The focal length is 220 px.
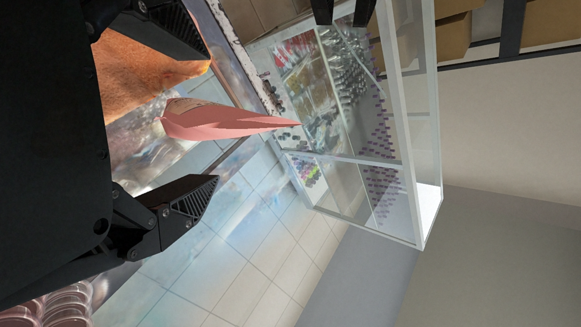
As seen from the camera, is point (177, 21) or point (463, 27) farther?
point (463, 27)

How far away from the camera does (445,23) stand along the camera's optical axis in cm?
138.6

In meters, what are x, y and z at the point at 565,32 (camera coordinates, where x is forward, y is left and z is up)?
(1.128, -1.414, 0.676)

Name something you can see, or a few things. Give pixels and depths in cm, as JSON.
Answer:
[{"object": "pink pouch", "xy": [189, 115], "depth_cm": 22.6}]

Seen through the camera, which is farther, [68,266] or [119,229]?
[119,229]

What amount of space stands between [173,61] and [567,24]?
1840 millimetres

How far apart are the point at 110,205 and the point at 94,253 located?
33 mm

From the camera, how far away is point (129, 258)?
95 mm

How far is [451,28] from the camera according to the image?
54.32 inches

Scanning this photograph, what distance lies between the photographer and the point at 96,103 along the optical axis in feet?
0.217

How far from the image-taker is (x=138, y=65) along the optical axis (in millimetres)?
295

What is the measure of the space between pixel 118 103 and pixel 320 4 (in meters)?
0.302

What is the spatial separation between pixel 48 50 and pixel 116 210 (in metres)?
0.059

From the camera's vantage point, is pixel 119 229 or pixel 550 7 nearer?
pixel 119 229

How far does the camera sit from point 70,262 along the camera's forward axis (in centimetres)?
7.7

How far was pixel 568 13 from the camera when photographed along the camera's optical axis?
108.2cm

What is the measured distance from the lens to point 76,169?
0.199 feet

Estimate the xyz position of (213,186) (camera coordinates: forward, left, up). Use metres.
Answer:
(0.170, 0.060, -0.018)
